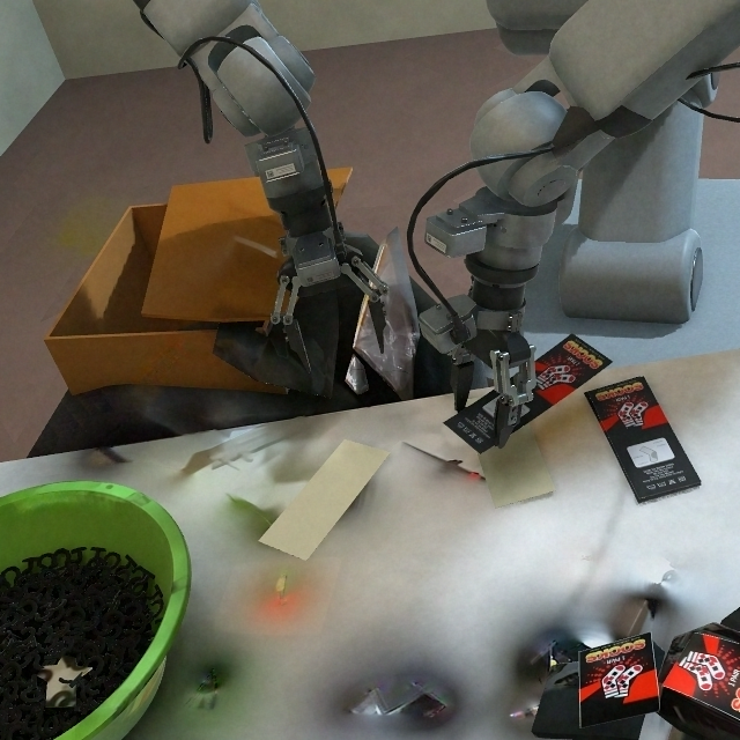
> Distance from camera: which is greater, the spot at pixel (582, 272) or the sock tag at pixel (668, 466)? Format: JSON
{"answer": "spot at pixel (582, 272)"}
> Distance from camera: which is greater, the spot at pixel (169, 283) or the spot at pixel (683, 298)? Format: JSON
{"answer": "spot at pixel (683, 298)"}
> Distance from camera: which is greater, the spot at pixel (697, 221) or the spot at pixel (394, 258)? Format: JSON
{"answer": "spot at pixel (697, 221)"}
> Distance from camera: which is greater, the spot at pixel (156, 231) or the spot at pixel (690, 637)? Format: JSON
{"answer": "spot at pixel (156, 231)"}
